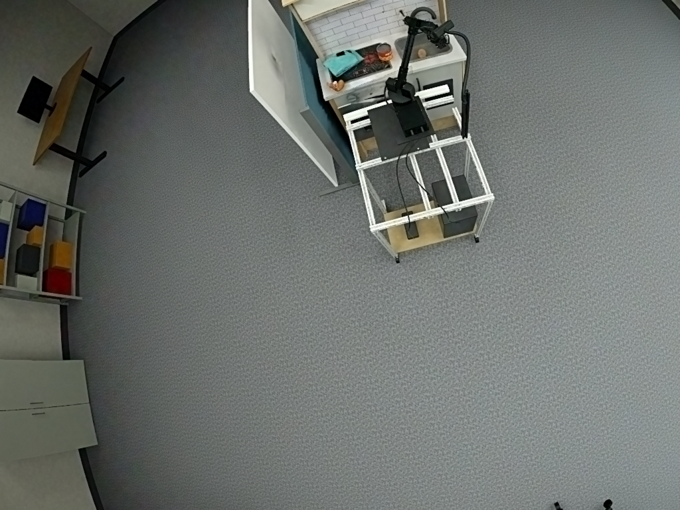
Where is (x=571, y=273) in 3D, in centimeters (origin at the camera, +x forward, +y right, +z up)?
(141.2, 122.8, -10.0)

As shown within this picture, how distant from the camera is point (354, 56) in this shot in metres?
1.285

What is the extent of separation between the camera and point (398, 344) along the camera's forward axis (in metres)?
1.646

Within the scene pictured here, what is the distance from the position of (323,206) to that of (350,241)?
0.929 ft

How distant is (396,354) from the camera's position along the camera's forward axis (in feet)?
5.378

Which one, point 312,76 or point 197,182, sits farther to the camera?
point 197,182

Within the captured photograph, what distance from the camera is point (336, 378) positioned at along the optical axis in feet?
5.620

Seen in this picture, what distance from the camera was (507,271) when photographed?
60.35 inches

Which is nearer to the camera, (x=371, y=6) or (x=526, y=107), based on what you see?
(x=371, y=6)

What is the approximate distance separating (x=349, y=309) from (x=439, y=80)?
49.82 inches

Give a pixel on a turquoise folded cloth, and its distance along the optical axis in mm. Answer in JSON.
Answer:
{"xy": [341, 66], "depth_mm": 1300}

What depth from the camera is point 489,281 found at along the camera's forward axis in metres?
1.556

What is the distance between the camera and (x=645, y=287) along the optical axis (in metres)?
1.235

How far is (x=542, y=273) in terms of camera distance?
146.9cm

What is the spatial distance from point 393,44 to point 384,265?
3.725 feet

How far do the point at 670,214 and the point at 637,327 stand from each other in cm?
74.8

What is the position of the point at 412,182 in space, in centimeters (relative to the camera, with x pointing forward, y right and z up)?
(178.5, 41.1, 41.5)
